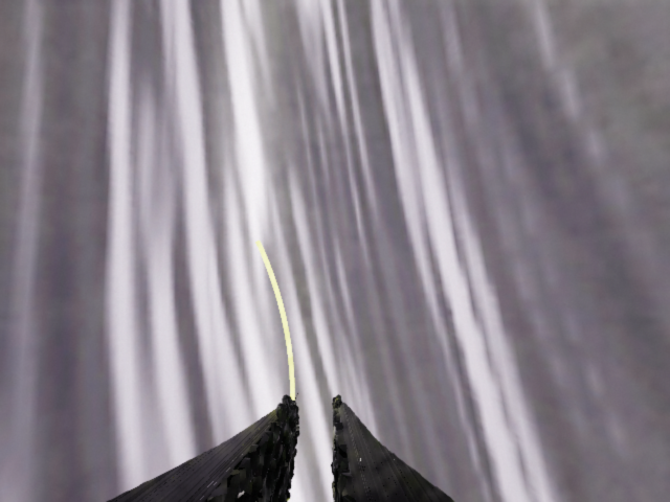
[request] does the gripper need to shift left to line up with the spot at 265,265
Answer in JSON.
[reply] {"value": true}
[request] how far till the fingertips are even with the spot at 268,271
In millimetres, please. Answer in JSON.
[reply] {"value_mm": 83}
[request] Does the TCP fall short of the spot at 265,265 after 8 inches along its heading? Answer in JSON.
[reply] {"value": false}
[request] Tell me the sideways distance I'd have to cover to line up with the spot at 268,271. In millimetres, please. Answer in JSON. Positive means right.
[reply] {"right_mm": -45}
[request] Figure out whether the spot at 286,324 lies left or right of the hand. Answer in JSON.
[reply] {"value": "left"}
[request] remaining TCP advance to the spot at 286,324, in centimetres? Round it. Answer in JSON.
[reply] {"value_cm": 8}
